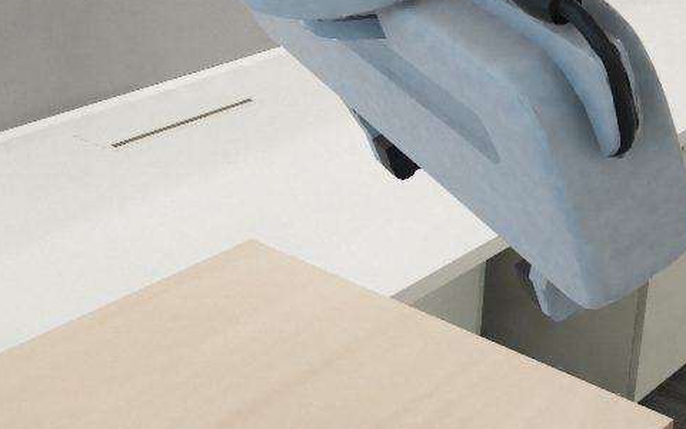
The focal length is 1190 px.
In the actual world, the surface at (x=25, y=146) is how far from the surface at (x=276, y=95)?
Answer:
0.41 metres
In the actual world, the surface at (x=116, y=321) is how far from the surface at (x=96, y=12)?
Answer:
0.88 metres
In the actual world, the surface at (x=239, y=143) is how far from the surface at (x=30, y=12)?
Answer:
0.34 metres
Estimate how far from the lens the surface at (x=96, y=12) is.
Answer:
1.72 metres
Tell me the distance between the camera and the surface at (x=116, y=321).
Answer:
0.94 metres
